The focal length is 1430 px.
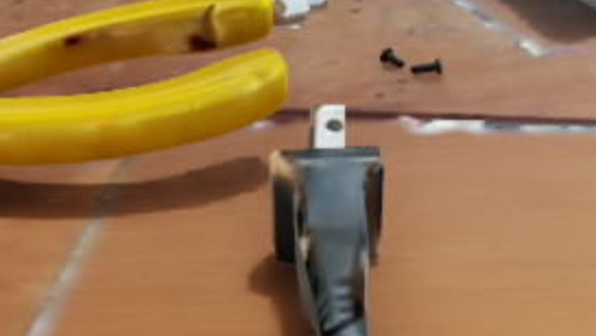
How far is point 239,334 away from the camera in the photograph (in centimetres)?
23.1

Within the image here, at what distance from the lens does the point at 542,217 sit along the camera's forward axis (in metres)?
0.26

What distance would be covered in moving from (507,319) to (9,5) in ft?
0.56

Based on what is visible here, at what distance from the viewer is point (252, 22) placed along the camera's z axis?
0.958 feet

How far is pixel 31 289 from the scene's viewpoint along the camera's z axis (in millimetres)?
244

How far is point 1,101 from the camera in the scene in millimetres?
267

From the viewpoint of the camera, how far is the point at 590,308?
23.5 cm

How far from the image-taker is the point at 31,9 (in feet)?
1.14

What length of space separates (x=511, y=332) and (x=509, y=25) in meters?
0.12

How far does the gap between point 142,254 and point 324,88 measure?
0.07 metres

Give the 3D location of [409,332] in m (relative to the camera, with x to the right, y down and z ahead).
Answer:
(0.018, 0.026, 0.230)

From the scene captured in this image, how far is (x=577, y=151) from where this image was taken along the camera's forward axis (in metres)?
0.28

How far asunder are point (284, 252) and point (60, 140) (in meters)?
0.05

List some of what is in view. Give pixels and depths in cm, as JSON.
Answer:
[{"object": "black plug", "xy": [337, 197], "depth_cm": 23.1}]

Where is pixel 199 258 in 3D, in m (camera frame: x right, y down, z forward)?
(-0.017, 0.016, 0.251)
